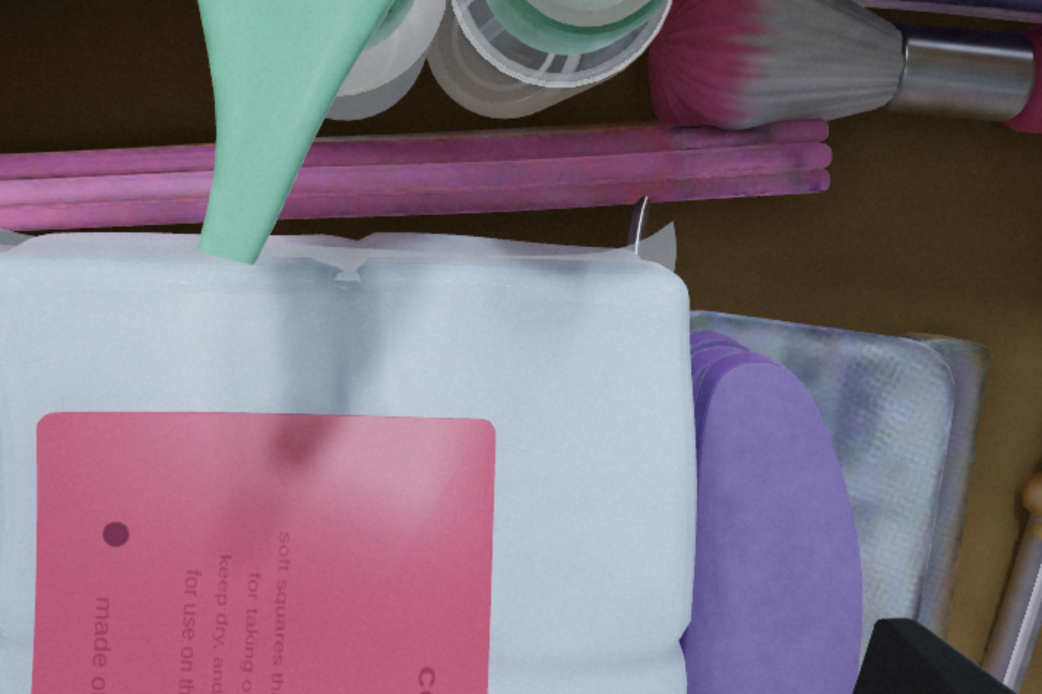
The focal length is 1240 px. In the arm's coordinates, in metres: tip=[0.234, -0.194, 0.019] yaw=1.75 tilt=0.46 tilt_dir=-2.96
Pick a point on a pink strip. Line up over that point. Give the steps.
Pink strip: at (504, 181)
Going straight down, the gripper lands at: (364, 528)
Error right in the picture ~ 0.022 m
Error up in the picture ~ 0.045 m
Picture right, in the arm's axes = (cos(yaw), sin(yaw)) = (cos(1.75), sin(1.75)) = (-0.178, 0.984)
Picture up, in the arm's axes = (-sin(yaw), cos(yaw)) = (-0.984, -0.178)
Move = error right * picture right + error up * picture up = 0.022 * (-0.178, 0.984) + 0.045 * (-0.984, -0.178) = (-0.048, 0.014) m
Target = tip + move = (0.234, -0.194) + (-0.048, 0.014) = (0.186, -0.180) m
Distance to move = sqrt((-0.048)**2 + 0.014**2) = 0.050 m
Already lined up (within 0.02 m)? 0.050 >= 0.02, so no
